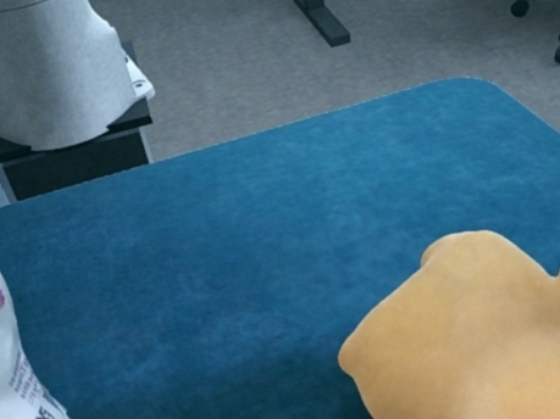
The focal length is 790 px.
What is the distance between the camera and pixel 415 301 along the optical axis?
1.361 ft

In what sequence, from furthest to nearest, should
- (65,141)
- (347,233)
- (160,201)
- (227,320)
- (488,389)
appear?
1. (65,141)
2. (160,201)
3. (347,233)
4. (227,320)
5. (488,389)

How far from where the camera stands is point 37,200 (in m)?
0.730

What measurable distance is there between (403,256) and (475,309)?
0.632ft

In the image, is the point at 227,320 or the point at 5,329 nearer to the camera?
the point at 5,329

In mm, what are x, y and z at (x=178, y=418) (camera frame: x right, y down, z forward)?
(-64, 132, 497)

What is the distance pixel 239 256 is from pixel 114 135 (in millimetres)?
259

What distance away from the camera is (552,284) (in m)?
0.421

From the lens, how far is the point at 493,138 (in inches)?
27.34

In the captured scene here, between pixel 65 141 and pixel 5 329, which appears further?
pixel 65 141

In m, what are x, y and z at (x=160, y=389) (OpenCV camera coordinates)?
(-0.079, 0.118, 0.519)

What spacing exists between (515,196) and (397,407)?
0.909ft

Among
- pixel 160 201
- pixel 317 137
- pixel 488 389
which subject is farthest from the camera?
pixel 317 137

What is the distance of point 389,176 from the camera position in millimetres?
673

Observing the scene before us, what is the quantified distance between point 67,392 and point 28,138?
34.6 cm

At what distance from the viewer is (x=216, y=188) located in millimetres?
700

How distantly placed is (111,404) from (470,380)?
0.247m

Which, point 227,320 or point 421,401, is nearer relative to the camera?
point 421,401

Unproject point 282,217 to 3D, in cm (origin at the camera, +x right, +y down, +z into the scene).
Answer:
(0.2, 0.6, 65.0)

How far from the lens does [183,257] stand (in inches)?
24.71

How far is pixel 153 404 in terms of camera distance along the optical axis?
0.509m

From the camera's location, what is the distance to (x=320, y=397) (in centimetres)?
49.3

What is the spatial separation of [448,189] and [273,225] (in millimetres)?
144
